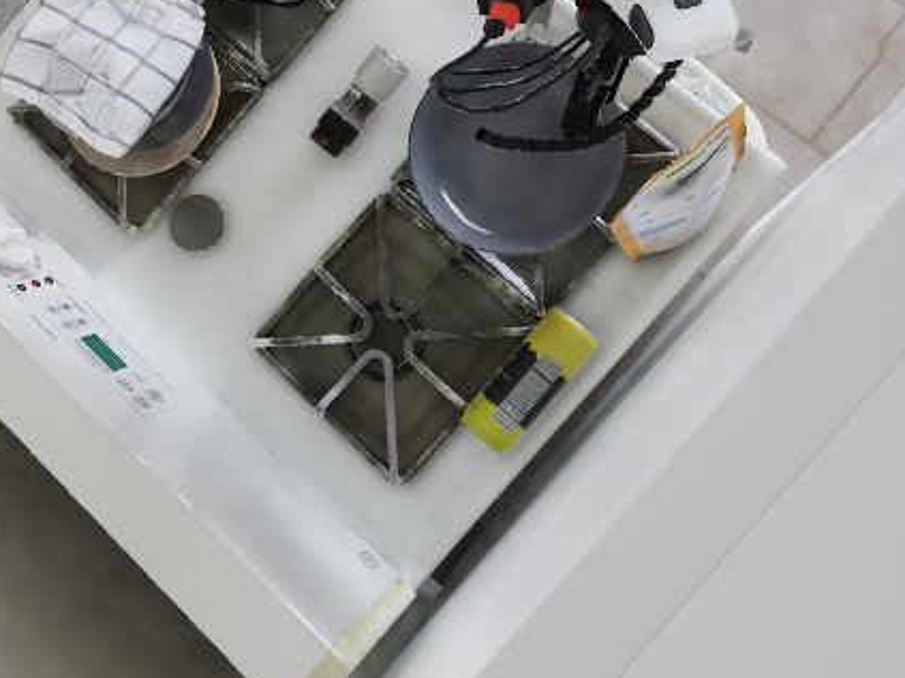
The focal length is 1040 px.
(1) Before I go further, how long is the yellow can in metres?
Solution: I'd put the yellow can at 0.145 metres.
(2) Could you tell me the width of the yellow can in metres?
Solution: My estimate is 0.057 metres.
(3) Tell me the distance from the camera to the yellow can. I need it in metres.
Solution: Close to 0.971 metres.
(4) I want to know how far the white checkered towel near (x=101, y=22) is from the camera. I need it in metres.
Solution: It's roughly 0.979 metres from the lens.
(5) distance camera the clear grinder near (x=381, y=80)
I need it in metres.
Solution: Depth: 1.057 metres.
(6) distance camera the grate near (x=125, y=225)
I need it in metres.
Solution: The depth is 1.104 metres.
